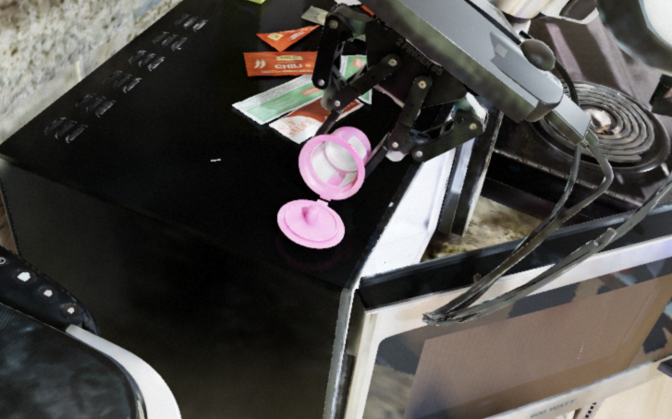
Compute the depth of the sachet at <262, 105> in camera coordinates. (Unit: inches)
26.9
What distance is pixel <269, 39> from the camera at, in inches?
30.1
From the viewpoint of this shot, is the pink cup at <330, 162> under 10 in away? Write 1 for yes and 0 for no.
0
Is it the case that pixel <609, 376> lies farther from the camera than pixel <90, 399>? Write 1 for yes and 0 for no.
1
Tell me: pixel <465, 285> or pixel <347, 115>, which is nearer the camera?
pixel <465, 285>
